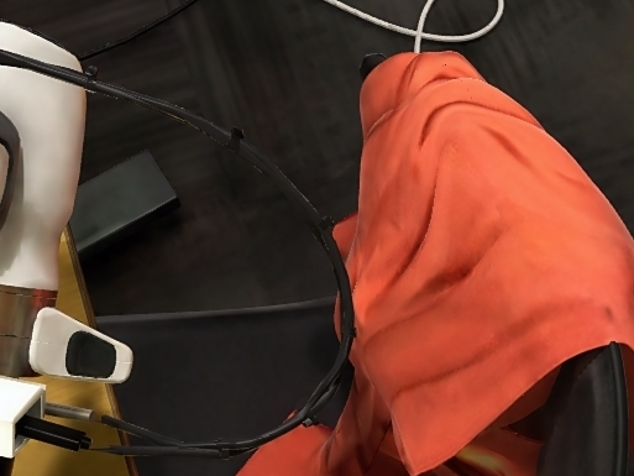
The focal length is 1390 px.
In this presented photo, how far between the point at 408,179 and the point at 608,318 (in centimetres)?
16.2

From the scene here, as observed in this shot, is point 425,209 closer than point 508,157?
No

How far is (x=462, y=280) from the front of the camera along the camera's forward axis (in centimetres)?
84.1

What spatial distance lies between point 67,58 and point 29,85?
0.03m

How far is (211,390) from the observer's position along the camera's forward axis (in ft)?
3.81

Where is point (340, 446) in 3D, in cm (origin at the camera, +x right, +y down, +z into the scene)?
(1.8, 15.8, 104.6)

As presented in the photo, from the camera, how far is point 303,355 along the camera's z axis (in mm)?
1166

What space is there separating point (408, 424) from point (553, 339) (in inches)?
5.52

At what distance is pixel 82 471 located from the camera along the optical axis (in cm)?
86.0

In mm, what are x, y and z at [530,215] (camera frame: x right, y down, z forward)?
(122, -13, 790)

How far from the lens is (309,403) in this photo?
2.179ft

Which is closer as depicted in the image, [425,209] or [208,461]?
[425,209]

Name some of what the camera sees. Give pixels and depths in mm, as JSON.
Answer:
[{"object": "coral red garment", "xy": [459, 277], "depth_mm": 843}]

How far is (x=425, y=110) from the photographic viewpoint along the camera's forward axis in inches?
33.43

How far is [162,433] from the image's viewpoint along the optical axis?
115.3 centimetres

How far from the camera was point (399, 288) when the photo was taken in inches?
34.45

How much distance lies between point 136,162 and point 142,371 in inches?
22.50
